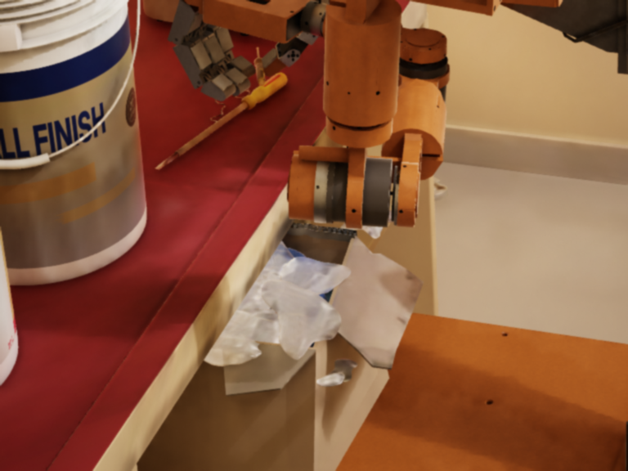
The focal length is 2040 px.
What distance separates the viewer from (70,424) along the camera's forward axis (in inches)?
89.80

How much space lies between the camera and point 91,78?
240.7 cm

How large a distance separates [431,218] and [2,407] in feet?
3.985

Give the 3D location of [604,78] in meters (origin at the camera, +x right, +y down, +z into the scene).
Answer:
(0.578, -0.312, 4.064)

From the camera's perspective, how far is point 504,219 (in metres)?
4.086

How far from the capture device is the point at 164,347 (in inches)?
93.61

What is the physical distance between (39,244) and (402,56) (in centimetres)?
50.3

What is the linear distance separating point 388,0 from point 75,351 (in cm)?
56.3

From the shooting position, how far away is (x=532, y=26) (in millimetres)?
4057

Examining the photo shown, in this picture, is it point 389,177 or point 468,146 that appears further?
point 468,146

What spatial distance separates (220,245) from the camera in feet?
8.375

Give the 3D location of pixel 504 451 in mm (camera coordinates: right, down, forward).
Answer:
(278, 315, 2978)

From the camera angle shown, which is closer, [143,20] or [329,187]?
[329,187]

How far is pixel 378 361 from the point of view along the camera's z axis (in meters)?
2.494

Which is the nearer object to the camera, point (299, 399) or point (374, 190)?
point (374, 190)

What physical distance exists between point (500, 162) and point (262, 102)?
4.730ft

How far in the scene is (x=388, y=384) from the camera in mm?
3134
